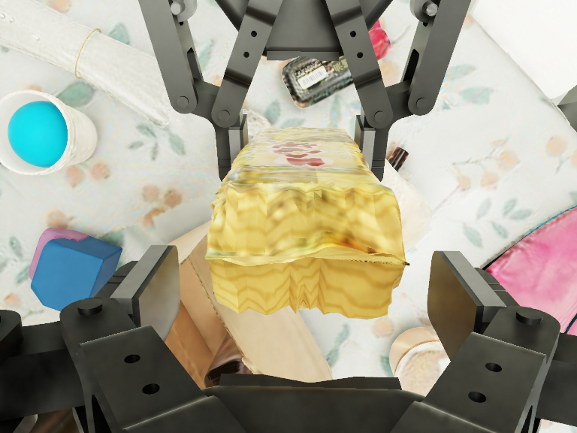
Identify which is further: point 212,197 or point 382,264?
point 212,197

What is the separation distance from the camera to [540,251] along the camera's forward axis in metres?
0.502

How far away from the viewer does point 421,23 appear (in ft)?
0.728

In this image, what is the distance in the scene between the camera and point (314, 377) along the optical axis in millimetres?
423

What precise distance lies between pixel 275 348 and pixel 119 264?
0.851 ft

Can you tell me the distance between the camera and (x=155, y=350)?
0.082 metres

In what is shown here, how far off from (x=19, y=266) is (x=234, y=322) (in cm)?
36.1

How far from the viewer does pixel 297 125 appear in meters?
0.515

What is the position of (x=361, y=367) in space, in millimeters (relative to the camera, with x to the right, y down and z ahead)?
(79, 164, 544)

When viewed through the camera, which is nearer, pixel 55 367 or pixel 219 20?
pixel 55 367

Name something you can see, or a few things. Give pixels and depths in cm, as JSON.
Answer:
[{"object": "gold snack package", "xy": [308, 239], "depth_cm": 14.3}]

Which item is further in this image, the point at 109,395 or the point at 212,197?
the point at 212,197

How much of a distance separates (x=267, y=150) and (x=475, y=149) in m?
0.364

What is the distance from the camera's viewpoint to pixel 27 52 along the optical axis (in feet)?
1.588

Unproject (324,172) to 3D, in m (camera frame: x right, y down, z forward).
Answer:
(0.012, -0.015, 0.171)

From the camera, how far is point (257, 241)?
0.476 ft

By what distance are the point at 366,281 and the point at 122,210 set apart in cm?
42.7

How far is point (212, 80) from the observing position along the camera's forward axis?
1.675ft
